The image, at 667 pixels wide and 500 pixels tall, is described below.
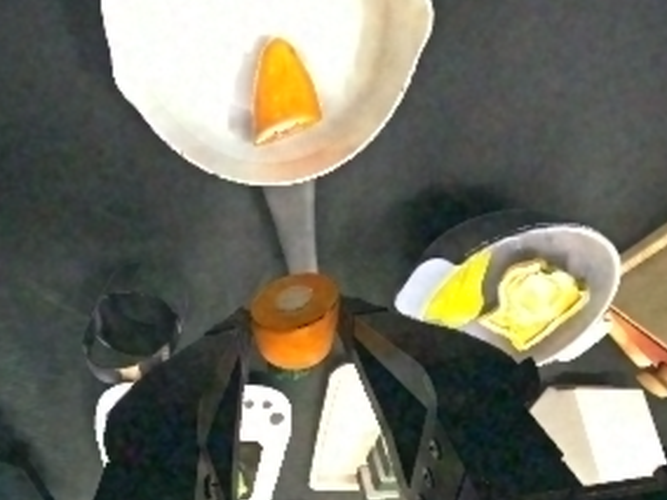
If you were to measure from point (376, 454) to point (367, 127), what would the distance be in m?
0.331

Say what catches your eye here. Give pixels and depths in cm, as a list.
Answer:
- orange toy food [285, 315]: 12.4 cm

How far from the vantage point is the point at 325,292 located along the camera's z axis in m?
0.132

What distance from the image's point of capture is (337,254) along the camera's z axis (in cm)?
24.0

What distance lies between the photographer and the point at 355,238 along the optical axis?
0.779ft

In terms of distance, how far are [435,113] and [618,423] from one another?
32.4 centimetres

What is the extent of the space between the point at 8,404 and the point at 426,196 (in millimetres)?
361

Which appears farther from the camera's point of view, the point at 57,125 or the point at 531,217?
the point at 531,217

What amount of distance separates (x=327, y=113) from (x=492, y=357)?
0.489 feet

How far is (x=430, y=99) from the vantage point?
0.208 metres

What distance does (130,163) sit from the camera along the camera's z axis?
0.184m

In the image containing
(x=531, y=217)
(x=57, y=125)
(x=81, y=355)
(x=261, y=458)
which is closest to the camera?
(x=57, y=125)

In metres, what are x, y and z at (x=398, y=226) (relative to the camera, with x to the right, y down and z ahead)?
(0.037, -0.010, 0.240)

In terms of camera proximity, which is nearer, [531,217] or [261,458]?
[531,217]

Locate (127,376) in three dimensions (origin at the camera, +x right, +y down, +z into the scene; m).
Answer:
(-0.110, 0.068, 0.161)

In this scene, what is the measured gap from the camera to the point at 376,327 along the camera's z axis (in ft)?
0.345

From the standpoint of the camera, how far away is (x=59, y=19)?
0.153 meters

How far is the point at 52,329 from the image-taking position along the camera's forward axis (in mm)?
216
